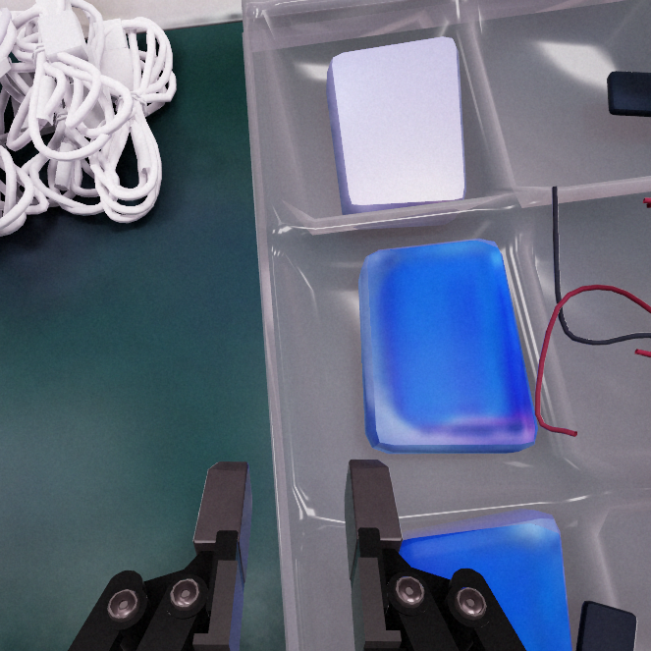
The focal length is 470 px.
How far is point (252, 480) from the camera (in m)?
0.172
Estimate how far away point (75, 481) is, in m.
0.173
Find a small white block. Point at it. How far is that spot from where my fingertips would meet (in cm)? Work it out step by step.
Where the fingertips would meet: at (298, 478), depth ≈ 10.7 cm
Small white block: at (410, 152), depth ≈ 17.4 cm
Ahead = object depth - fingertip depth = 17.4 - 10.7 = 6.7 cm
Right of the fingertips ≈ 4.1 cm
Down from the fingertips ≈ -10.5 cm
Straight-line distance = √(ahead² + right² + down²) = √(6.7² + 4.1² + (-10.5)²) = 13.1 cm
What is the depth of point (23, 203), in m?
0.172
